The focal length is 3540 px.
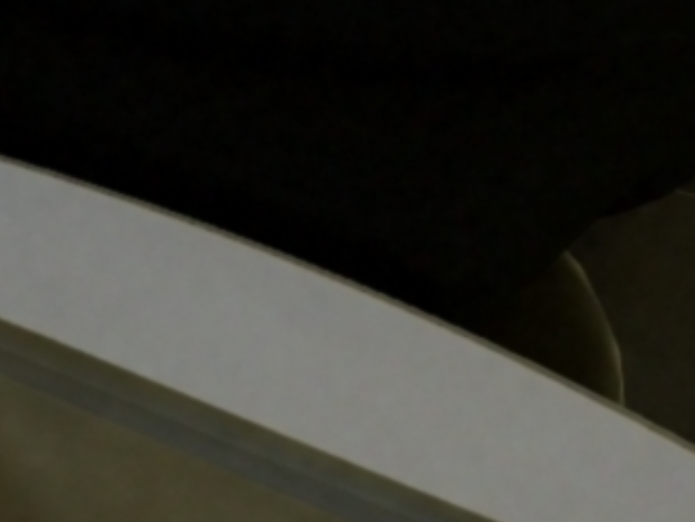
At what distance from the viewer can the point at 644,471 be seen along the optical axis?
2.273ft

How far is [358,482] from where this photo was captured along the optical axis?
1.040ft

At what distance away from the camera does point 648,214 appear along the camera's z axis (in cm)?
96.5

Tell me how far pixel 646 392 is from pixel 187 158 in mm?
248

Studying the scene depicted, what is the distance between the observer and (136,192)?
791 mm

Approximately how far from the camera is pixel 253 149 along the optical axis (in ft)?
2.54

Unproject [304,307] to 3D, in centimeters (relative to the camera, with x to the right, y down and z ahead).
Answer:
(-0.9, 1.0, 73.3)

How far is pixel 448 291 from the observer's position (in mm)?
757

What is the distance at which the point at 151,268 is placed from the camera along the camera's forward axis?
2.439 ft

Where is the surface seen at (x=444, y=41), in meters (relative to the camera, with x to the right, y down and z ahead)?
(0.021, -0.048, 0.781)

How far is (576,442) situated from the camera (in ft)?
2.30

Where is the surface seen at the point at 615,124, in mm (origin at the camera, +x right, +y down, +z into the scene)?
(59, -30, 789)

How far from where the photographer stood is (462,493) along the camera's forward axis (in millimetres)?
690
